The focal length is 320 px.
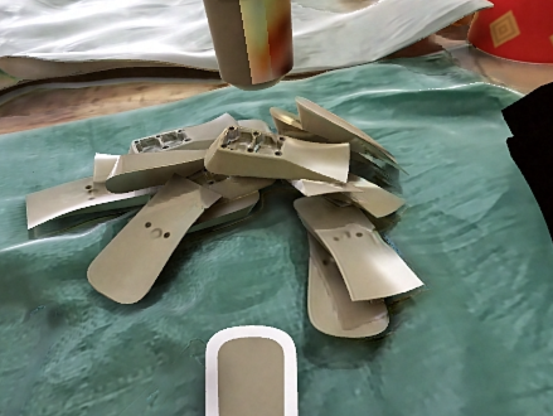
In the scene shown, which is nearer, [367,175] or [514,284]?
[514,284]

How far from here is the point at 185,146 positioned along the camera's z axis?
28.8 centimetres

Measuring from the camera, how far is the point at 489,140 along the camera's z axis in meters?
0.33

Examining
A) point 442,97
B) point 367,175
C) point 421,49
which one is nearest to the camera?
point 367,175

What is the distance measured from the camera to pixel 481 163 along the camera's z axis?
0.960 feet

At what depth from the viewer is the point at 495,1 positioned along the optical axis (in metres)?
0.47

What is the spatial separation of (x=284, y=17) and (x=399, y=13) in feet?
1.55

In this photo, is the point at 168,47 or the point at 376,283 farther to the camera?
the point at 168,47

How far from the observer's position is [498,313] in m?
0.20

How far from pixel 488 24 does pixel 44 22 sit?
0.78 metres

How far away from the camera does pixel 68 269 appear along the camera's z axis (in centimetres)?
22.1

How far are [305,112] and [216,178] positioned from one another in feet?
0.30

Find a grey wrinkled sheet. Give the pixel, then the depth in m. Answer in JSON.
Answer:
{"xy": [90, 23], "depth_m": 0.674}

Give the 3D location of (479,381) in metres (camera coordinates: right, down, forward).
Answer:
(0.108, 0.094, 0.162)

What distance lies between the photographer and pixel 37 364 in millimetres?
183

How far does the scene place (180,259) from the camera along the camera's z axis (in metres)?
0.24

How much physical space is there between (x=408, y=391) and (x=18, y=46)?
769mm

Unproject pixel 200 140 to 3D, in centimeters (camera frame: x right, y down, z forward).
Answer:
(-6.9, -5.6, 29.5)
